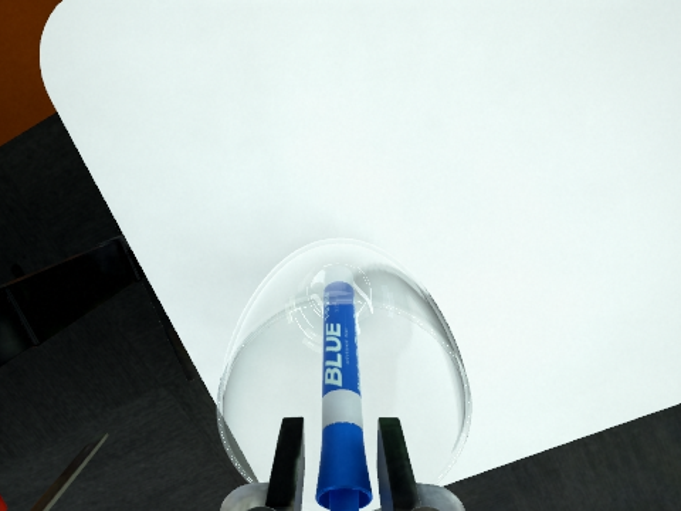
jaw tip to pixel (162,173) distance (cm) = 16.8
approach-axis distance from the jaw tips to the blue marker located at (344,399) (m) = 0.017
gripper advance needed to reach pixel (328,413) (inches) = 0.5
